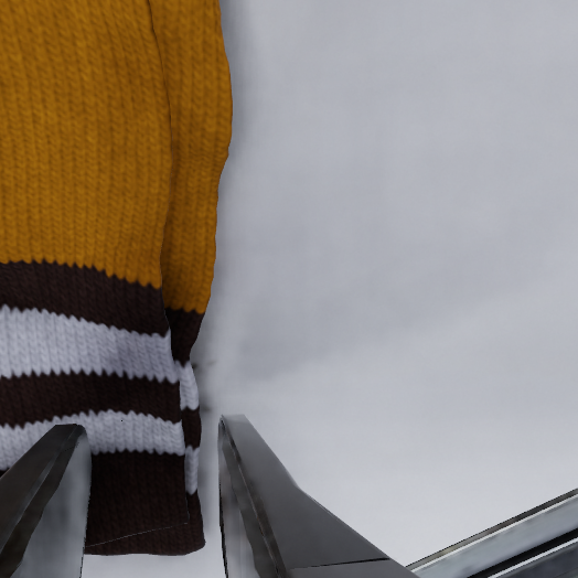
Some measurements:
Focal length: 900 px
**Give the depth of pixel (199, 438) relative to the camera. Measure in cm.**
16.2

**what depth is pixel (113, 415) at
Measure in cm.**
15.7

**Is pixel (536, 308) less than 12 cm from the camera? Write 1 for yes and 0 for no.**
0

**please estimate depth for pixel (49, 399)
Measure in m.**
0.152

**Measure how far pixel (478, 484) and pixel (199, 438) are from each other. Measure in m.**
0.059

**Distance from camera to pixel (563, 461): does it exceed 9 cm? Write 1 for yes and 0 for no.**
1

